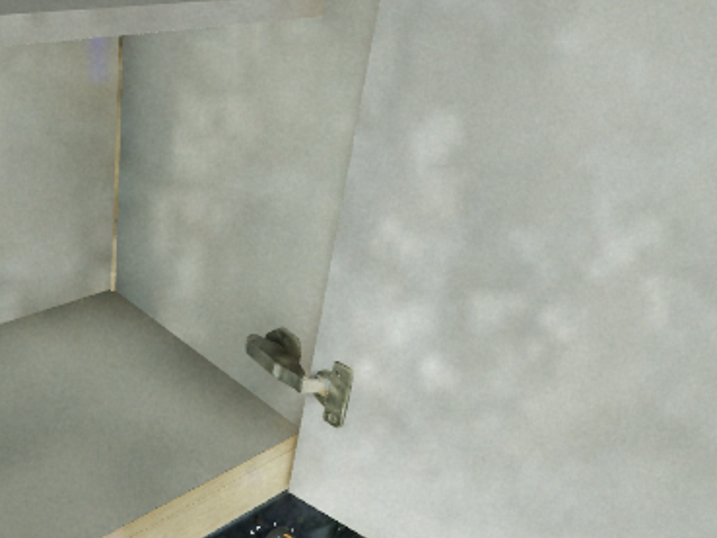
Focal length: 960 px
How far is pixel [189, 344] from where the picture was taken?
1) 605 mm
2) 956 mm
2)
Calculate the distance from pixel [70, 451] to pixel [304, 61].
1) 124 mm
2) 72 mm
3) 213 mm
4) 368 mm
4)
Who's farther from the camera here, pixel [201, 218] or pixel [304, 61]?
1) pixel [201, 218]
2) pixel [304, 61]
1)
does pixel [375, 321] exceed 2000 mm in distance from the camera
1) No
2) Yes
1)
What's the depth to pixel [508, 305]?
1) 698 mm
2) 1368 mm
1)
Can you tell how far pixel [133, 492] is from the camera?
1) 473 mm
2) 771 mm
2)
Let me know the depth of pixel [70, 451].
1) 1696 mm
2) 378 mm
3) 800 mm
3)
